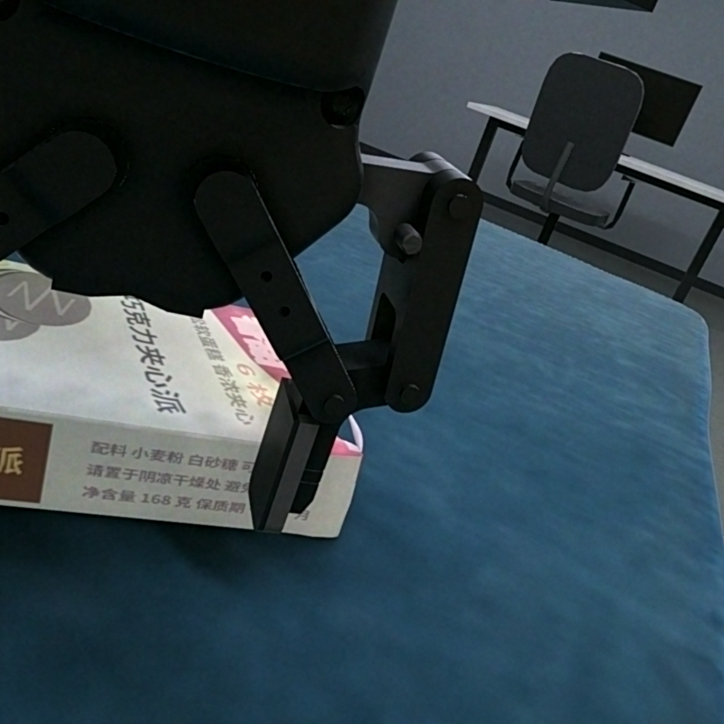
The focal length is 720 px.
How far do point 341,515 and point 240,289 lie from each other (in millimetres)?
109

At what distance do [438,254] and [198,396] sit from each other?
10.5 cm

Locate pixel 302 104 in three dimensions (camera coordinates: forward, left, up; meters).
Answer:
(0.139, 0.012, 0.050)

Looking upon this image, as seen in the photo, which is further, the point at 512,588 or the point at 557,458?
the point at 557,458

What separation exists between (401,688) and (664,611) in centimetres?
12.4

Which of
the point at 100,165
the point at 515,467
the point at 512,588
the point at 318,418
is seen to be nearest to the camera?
the point at 100,165

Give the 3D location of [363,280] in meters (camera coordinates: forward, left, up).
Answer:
(0.505, -0.001, 0.057)

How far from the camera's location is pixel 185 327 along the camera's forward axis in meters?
0.27

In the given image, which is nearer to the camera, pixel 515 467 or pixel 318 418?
pixel 318 418

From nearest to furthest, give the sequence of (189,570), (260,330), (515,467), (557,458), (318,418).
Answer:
(318,418) → (189,570) → (260,330) → (515,467) → (557,458)

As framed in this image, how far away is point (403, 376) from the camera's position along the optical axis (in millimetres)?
174

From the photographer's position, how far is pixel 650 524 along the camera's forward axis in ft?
1.06

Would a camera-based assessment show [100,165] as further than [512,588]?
No

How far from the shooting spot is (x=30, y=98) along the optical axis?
12.8cm

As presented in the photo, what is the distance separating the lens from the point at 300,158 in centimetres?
14.4

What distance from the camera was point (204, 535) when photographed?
0.737 ft

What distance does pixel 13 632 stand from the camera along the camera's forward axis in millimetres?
174

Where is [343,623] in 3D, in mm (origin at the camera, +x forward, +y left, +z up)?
(211, 5, -77)

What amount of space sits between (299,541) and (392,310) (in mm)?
92

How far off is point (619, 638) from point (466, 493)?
7.9 cm

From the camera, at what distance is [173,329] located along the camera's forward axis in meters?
0.27

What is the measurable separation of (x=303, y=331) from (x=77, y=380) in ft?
0.31

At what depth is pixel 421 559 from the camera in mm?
249
